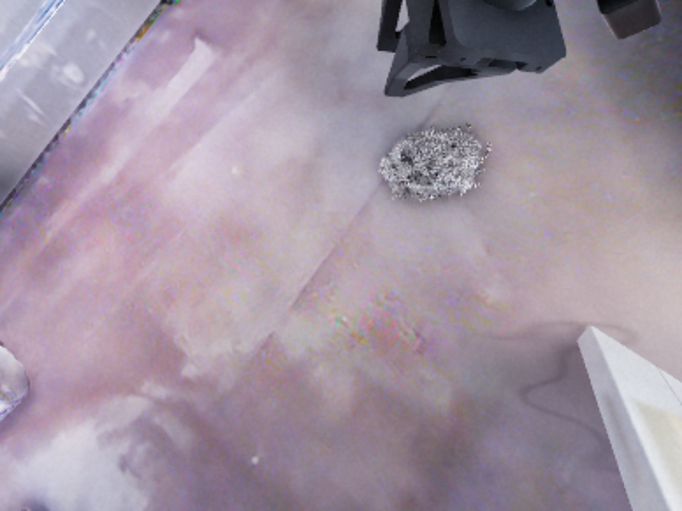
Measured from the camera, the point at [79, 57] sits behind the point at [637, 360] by 5.4 cm.
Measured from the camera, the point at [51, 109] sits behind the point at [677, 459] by 17.1 cm.
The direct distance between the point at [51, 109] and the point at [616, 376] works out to 42.8 cm.
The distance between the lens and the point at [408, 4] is 24.2 cm.
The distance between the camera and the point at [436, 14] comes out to 23.3 cm.
